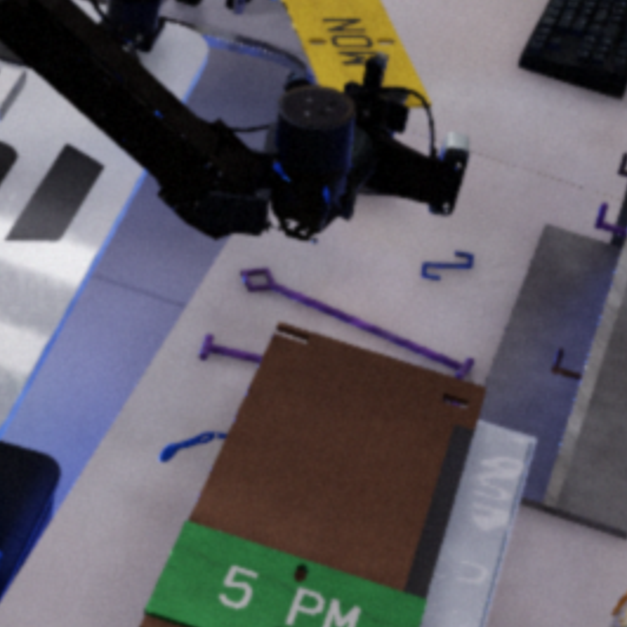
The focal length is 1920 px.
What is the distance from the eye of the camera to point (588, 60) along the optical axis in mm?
2265

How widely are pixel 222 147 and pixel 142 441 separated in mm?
304

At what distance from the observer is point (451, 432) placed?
1.62 m

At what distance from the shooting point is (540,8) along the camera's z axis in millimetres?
2410

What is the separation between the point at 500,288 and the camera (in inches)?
77.09

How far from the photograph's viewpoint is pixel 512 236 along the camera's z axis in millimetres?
2029

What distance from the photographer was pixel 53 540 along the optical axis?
1609 millimetres

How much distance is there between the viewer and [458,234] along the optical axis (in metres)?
2.02

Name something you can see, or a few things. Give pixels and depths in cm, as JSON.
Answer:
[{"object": "green plaque", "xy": [328, 614], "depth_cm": 143.2}, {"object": "file bag", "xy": [463, 590], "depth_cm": 149.2}, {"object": "brown board", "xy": [392, 444], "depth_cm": 159.2}]

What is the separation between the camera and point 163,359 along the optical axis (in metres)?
1.80

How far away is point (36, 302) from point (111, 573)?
0.34 meters

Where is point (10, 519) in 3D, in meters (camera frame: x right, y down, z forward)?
(-0.377, 0.255, 2.435)

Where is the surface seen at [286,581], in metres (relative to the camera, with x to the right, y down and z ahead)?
(-0.020, 0.198, 1.449)

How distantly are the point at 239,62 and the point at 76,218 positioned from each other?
1.69m
